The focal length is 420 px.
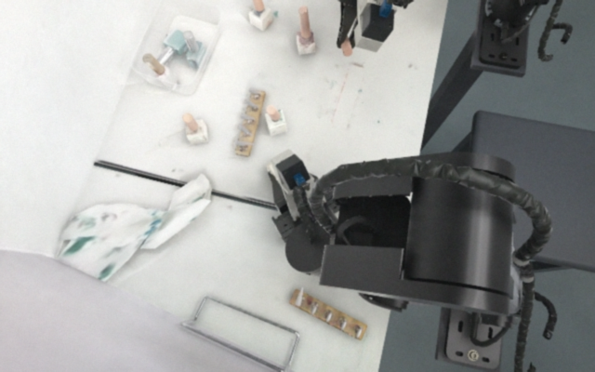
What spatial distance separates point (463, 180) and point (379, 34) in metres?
0.321

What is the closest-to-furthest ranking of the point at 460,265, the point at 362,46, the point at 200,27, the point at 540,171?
the point at 460,265 → the point at 362,46 → the point at 200,27 → the point at 540,171

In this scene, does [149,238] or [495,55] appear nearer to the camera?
[149,238]

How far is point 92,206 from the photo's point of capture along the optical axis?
0.648 metres

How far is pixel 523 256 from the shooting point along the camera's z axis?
292 mm

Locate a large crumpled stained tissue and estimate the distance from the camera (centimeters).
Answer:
(103, 233), 62.7 centimeters

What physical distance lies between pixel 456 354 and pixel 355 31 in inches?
17.34

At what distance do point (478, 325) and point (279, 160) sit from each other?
35.1 centimetres

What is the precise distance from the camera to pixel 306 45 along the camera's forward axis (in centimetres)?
69.1

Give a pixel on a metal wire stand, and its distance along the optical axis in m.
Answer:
(207, 336), 0.524 m

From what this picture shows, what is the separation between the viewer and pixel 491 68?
2.254ft

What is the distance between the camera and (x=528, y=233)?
0.924 meters

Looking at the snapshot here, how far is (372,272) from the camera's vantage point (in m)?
0.270

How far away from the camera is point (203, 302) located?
1.995ft

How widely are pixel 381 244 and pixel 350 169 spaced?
0.307 ft

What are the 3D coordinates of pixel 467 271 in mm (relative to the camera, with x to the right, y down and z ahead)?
(95, 47, 236)

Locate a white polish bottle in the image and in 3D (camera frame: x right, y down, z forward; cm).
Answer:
(262, 19), at (-5.8, -27.7, 70.4)

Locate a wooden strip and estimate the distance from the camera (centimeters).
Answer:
(323, 308), 59.9 centimeters

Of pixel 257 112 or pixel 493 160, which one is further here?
pixel 257 112

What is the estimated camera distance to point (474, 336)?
55.7cm

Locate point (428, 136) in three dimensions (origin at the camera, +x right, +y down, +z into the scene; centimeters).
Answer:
(36.4, -13.9, 117.7)
